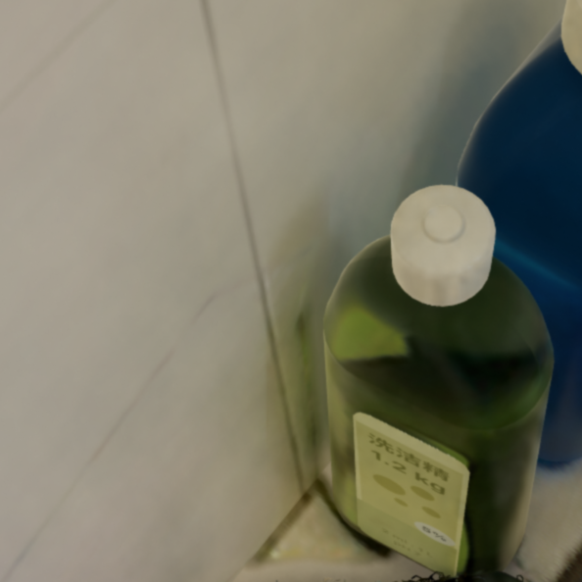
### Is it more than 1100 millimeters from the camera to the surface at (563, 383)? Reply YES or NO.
NO

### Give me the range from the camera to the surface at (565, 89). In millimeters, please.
The camera depth at the surface at (565, 89) is 453 millimeters.

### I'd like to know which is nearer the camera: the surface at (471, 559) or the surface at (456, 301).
Between the surface at (471, 559) and the surface at (456, 301), the one that comes first in depth is the surface at (456, 301).

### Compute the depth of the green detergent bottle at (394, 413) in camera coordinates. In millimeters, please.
The camera sees the green detergent bottle at (394, 413) at a depth of 481 millimeters.

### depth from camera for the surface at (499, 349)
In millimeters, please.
The distance from the camera to the surface at (499, 349) is 434 millimeters.

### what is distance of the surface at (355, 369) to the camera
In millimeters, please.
The range from the camera to the surface at (355, 369) is 468 millimeters.

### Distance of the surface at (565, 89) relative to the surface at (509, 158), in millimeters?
The surface at (509, 158) and the surface at (565, 89) are 31 millimeters apart.

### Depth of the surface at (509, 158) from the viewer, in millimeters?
Along the camera's viewing axis, the surface at (509, 158) is 469 millimeters out.

